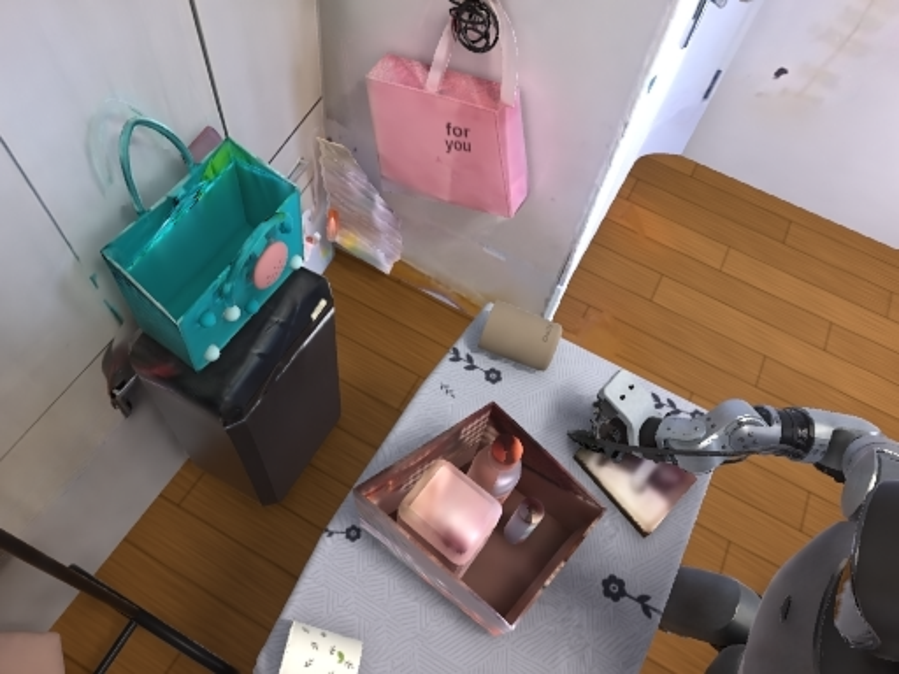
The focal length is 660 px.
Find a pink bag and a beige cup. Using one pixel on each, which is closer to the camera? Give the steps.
Pink bag: at (471, 153), depth: about 132.4 cm
Beige cup: at (538, 343), depth: about 93.0 cm
Compare the depths: 93.0 < 132.4
Closer: beige cup
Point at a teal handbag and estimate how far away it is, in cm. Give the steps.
Position in the image: (230, 197)
Opposite edges: (126, 301), (248, 151)
Size in the image = sqrt((248 - 126)^2 + (301 - 151)^2) = 193 px
Real size: about 31.4 cm
Depth = focal length * real size / size in the image = 660 * 31.4 / 193 = 107.4 cm
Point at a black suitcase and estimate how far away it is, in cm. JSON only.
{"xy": [251, 406], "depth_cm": 112.9}
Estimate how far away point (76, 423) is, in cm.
115.8
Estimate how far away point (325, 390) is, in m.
1.474
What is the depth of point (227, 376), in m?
1.097
